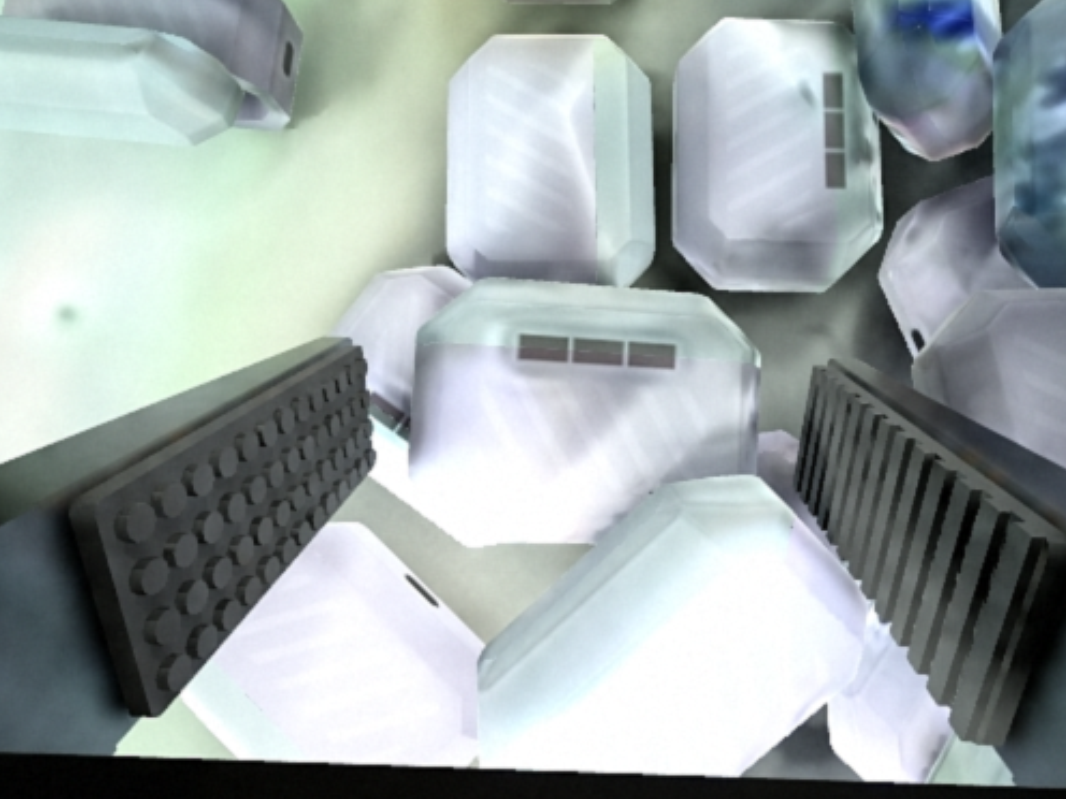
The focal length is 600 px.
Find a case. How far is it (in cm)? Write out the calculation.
Location: (768, 153)
Opposite edges: (778, 19), (778, 291)
Apparent span = 291 - 19 = 272 px
Actual span: about 5.6 cm
Depth = focal length * actual span / apparent span = 600 * 5.6 / 272 = 12.4 cm
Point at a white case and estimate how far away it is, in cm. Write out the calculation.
Location: (660, 402)
Opposite edges: (410, 404), (758, 424)
Apparent span = sqrt((758 - 410)^2 + (424 - 404)^2) = 349 px
Actual span: about 5.7 cm
Depth = focal length * actual span / apparent span = 600 * 5.7 / 349 = 9.8 cm
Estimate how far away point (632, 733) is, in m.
0.082
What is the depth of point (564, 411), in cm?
9.3
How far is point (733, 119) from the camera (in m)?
0.121
